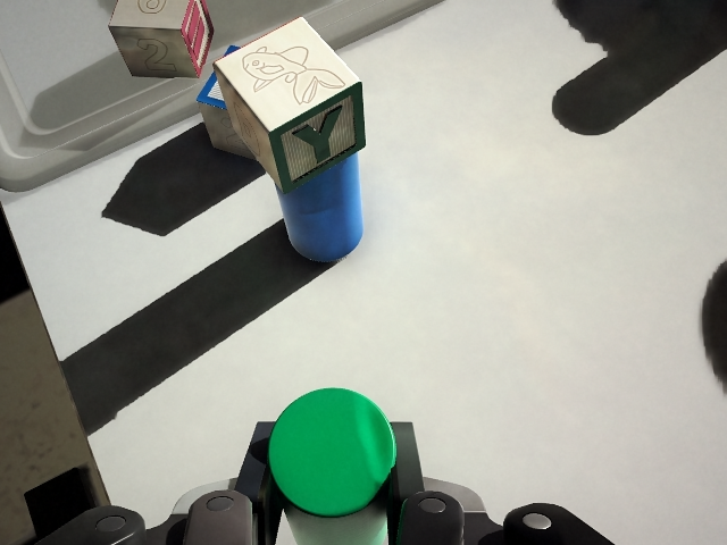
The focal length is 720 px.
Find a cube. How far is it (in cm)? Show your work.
Pixel: (303, 100)
Edges: (257, 38), (333, 165)
Span in pixels = √((333 − 257)² + (165 − 38)²) = 148 px
Actual span ≈ 4.2 cm
Depth = focal length × actual span / span in pixels = 720 × 4.2 / 148 = 20.4 cm
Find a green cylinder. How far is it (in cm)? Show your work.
Pixel: (318, 445)
Edges: (268, 466), (394, 466)
Span in pixels = 394 − 268 = 126 px
Actual span ≈ 2.7 cm
Depth = focal length × actual span / span in pixels = 720 × 2.7 / 126 = 15.4 cm
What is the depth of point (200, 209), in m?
0.284
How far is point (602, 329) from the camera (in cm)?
25.4
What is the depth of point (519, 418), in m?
0.241
